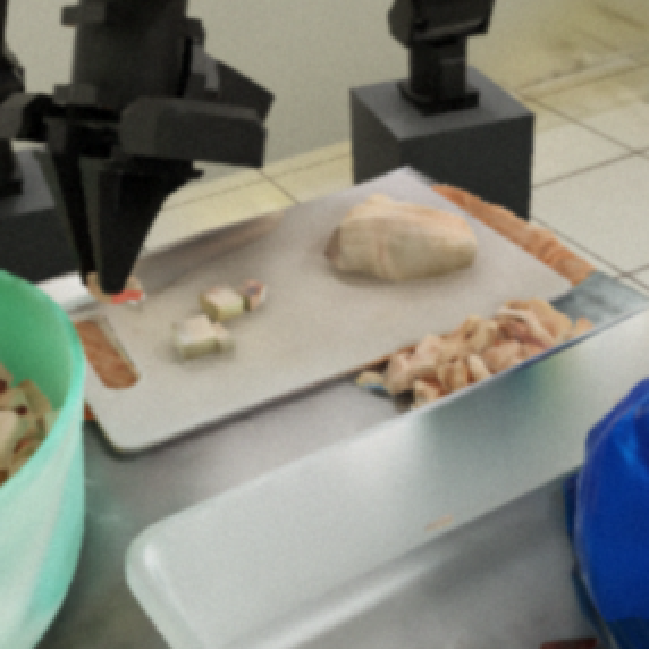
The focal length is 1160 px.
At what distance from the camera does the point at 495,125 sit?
114.4 cm

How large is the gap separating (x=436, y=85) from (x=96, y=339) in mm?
468

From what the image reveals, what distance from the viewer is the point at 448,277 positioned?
904 millimetres

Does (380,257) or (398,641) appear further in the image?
(380,257)

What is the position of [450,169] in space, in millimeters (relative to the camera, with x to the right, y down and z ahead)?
(123, -154, 1154)

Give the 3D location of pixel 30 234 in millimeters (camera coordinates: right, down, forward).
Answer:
(-270, -82, 1042)

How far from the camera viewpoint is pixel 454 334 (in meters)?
0.82

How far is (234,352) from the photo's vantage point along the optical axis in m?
0.83

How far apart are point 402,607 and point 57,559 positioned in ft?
0.61

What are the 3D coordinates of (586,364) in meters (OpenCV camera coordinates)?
(0.154, 0.022, 0.717)

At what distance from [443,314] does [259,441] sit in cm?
18.3

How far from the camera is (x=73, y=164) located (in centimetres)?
59.2

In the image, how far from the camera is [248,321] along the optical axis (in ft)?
2.84

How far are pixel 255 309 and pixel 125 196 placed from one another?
1.023ft

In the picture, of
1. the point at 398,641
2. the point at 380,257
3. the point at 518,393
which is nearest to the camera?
the point at 398,641

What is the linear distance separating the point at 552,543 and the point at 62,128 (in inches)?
14.04

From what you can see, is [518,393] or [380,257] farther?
[380,257]

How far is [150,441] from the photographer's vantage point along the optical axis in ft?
2.48

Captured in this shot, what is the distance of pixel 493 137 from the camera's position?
1.15m

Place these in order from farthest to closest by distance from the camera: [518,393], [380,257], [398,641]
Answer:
[380,257] > [518,393] > [398,641]

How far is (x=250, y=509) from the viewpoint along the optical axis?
0.61 m

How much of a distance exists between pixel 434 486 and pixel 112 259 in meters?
0.23
